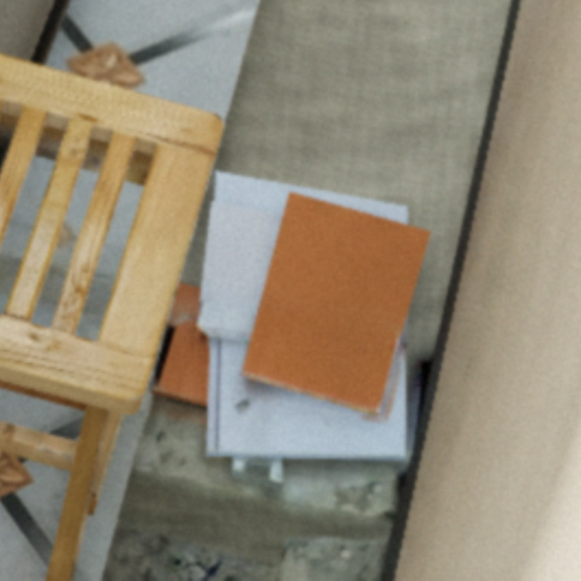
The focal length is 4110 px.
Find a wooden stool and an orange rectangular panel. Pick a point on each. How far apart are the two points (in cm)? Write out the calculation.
Wooden stool: pixel (95, 385), depth ≈ 390.6 cm
Orange rectangular panel: pixel (354, 289), depth ≈ 449.4 cm
Offset in the image plane ≈ 28.7 cm
Depth offset = 449.4 - 390.6 = 58.8 cm
Distance = √(offset in the image plane² + depth offset²) = √(28.7² + 58.8²) = 65.4 cm
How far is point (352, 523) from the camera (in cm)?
440.2
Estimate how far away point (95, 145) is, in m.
4.148
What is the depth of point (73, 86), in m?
4.141
